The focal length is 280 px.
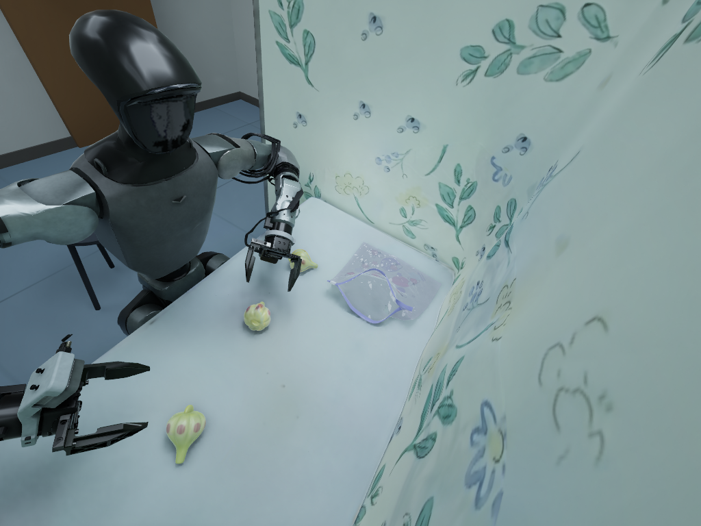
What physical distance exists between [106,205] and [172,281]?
1.091 ft

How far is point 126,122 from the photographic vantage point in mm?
361

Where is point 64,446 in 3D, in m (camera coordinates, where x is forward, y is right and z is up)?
(0.323, -0.327, -0.209)

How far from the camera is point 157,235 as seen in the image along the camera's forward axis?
50.9 centimetres

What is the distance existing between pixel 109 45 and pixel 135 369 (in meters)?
0.419

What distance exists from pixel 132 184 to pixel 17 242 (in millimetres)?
151

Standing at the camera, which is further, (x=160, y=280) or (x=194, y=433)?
(x=160, y=280)

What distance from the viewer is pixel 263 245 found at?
591mm

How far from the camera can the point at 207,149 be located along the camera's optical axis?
0.541m

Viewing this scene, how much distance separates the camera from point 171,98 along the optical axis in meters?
0.376

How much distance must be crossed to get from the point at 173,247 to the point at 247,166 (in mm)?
235

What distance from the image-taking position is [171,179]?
47.7 centimetres

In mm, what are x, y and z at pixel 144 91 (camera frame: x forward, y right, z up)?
(329, -239, 199)

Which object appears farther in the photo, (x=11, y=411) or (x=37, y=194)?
(x=37, y=194)

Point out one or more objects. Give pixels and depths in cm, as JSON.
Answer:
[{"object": "garlic bulb", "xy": [257, 319], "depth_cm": 63.3}, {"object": "clear zipper bag", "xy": [400, 293], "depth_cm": 74.5}]

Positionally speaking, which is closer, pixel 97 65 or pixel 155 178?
pixel 97 65

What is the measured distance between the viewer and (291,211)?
628 millimetres

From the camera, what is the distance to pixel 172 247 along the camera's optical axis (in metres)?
0.576
